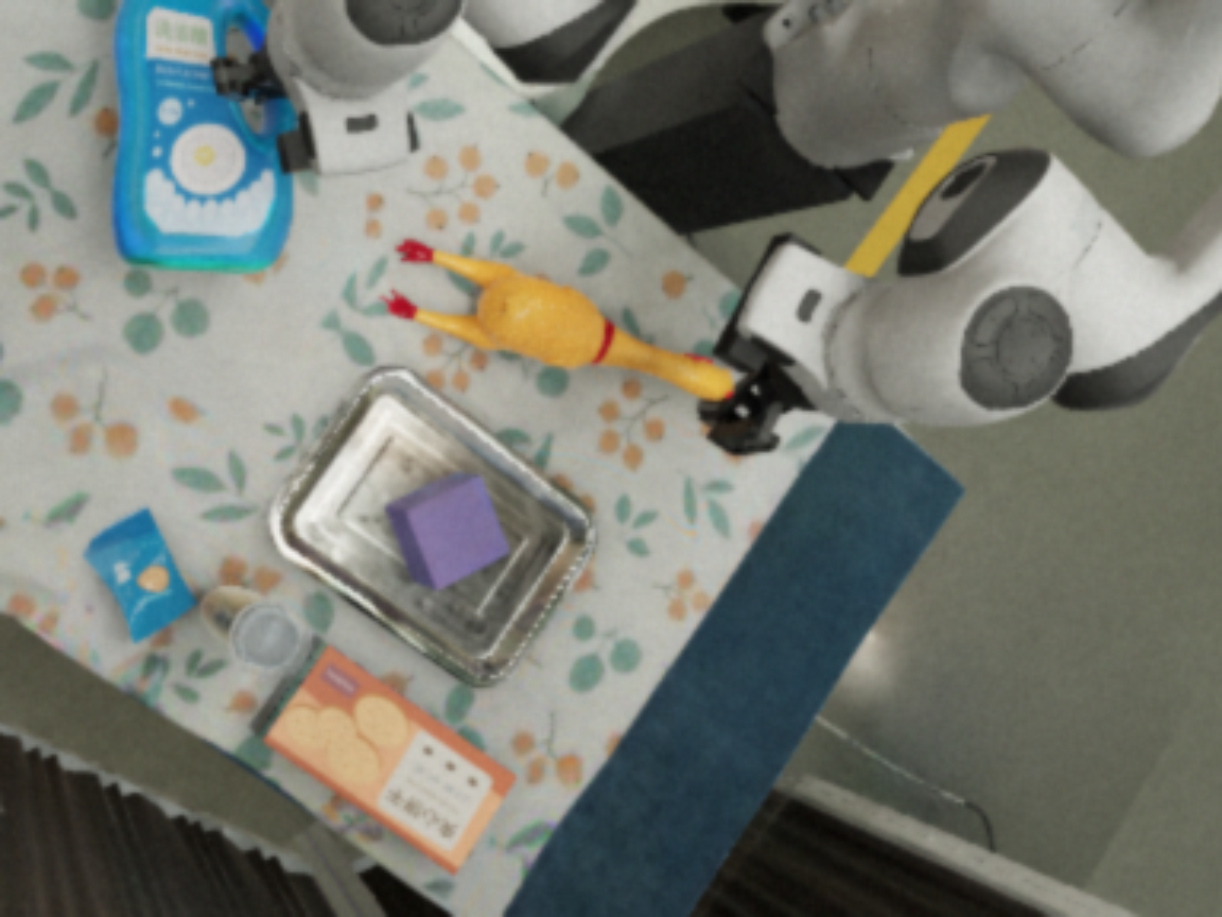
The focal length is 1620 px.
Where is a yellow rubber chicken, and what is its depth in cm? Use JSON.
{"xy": [577, 339], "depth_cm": 135.6}
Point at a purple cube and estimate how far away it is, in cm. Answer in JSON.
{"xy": [428, 533], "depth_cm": 129.5}
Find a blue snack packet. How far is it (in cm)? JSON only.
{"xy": [147, 590], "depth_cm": 125.9}
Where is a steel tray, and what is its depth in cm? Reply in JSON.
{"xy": [345, 495], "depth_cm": 134.0}
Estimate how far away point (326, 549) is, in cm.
133.6
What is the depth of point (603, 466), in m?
1.43
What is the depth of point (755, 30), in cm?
157.6
